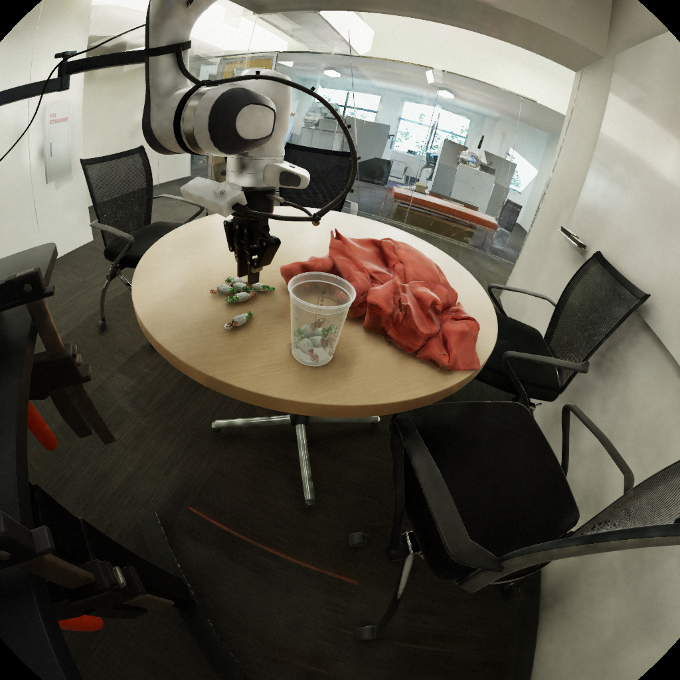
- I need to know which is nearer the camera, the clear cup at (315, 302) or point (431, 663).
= clear cup at (315, 302)
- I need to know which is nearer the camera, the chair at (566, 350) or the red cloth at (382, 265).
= red cloth
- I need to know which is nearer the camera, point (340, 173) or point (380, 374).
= point (380, 374)
